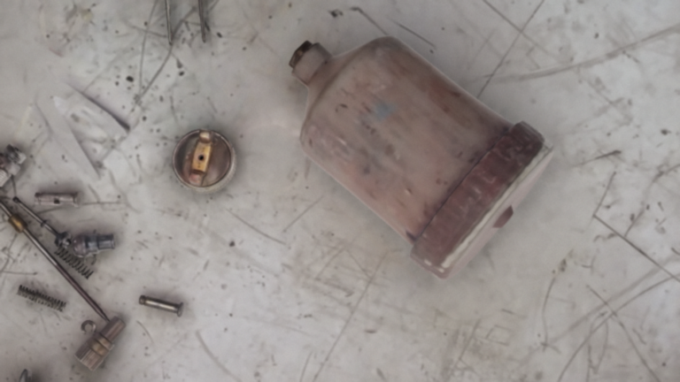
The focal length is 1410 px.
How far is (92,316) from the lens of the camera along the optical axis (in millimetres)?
810

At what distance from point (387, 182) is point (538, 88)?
0.14m

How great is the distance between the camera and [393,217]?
0.75 meters

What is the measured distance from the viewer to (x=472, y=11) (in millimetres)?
830

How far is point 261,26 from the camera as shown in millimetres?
830

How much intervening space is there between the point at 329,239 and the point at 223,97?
0.10 meters

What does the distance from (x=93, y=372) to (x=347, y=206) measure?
0.571 feet

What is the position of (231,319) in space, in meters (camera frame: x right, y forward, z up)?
(-0.062, 0.809, -0.074)

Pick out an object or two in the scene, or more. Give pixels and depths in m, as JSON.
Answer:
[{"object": "dark valve plug", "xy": [85, 245], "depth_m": 0.802}, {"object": "long fluid needle", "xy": [18, 224], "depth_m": 0.809}, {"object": "knurled knob", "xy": [86, 353], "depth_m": 0.794}]

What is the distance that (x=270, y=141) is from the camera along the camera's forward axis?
2.696 ft

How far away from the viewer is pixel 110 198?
0.82m

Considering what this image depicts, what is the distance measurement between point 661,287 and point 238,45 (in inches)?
11.15

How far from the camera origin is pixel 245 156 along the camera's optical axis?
2.692 feet

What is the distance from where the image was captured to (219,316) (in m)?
0.81

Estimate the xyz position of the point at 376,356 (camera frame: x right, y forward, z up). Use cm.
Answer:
(2.1, 80.6, -9.5)

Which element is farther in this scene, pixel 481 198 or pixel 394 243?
pixel 394 243

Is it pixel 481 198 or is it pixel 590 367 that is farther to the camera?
pixel 590 367
